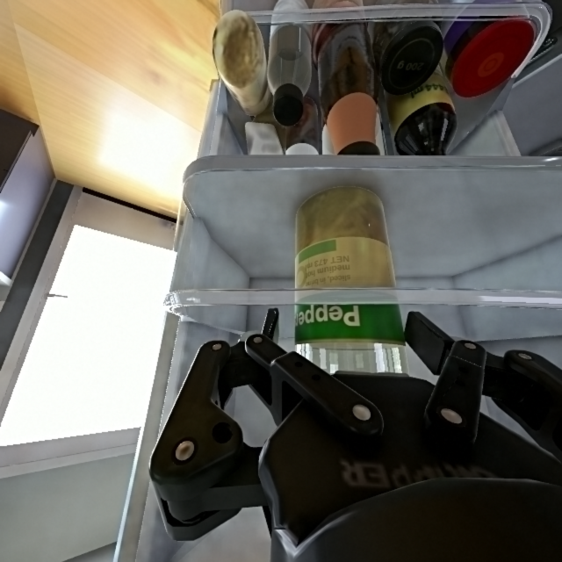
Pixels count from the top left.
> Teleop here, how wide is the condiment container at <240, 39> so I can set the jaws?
1.9 inches
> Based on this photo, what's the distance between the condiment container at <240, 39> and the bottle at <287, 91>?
2.4 inches
